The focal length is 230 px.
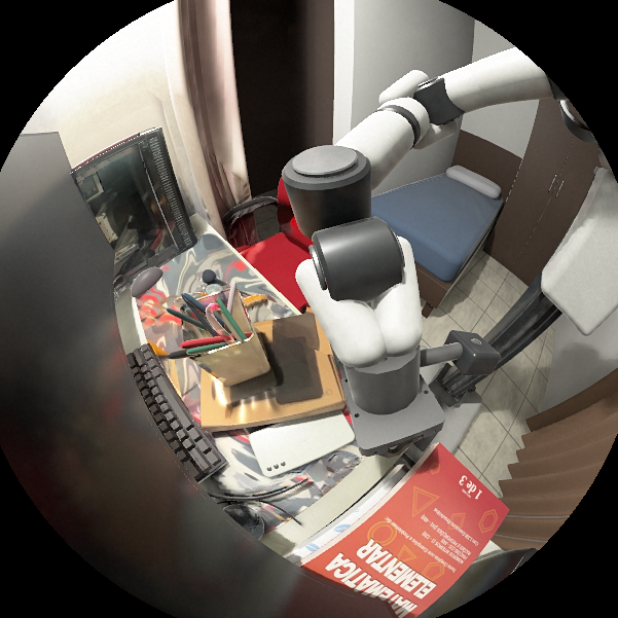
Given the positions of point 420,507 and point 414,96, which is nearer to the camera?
point 420,507

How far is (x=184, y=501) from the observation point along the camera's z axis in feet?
0.422

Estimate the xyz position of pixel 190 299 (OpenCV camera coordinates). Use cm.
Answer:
(-16.3, -1.3, 29.0)

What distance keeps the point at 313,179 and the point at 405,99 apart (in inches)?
9.15

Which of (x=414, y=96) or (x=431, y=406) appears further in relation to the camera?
(x=414, y=96)

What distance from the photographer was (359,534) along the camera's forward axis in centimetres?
15.8

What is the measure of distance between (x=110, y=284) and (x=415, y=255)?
52.26 inches

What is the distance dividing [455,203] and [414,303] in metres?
1.820

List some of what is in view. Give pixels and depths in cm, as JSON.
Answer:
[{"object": "flat white slab", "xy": [297, 450], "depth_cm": 29.7}, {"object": "red book", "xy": [436, 536], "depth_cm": 14.1}, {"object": "dark grey mouse", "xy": [138, 285], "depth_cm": 48.5}, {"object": "beige pen holder", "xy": [254, 360], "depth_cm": 30.3}]

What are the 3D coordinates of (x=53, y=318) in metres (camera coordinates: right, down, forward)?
(-0.244, 0.009, 0.123)

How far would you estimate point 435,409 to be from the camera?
5.46 inches

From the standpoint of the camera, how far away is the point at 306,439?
1.009ft

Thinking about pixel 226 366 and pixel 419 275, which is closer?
pixel 226 366

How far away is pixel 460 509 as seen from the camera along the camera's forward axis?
0.515 feet

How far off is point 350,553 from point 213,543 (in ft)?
0.488

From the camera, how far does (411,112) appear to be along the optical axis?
0.182 m

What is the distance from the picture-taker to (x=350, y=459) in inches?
11.60

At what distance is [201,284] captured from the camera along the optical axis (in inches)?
20.22
